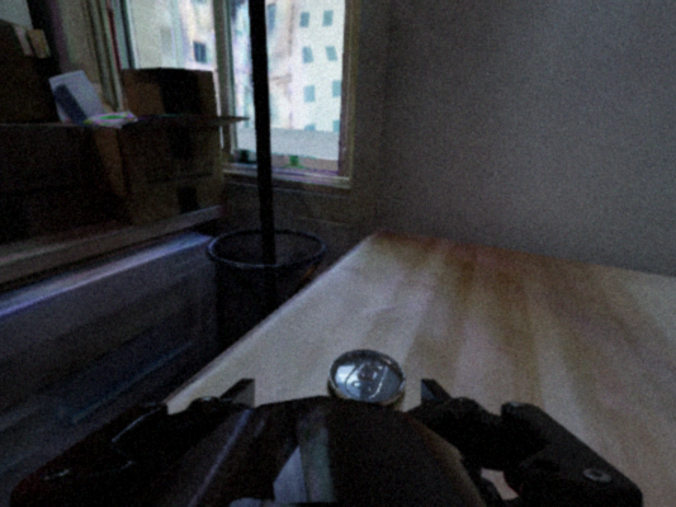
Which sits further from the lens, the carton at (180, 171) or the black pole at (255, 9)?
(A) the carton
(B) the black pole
A

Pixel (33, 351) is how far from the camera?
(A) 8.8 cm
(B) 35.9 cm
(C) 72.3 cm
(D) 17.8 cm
C

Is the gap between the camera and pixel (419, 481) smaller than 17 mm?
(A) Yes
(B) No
B

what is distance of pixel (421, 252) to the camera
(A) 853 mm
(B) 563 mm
A

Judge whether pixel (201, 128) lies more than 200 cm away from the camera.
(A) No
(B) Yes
A

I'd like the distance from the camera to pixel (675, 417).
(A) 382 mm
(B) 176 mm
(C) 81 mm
A

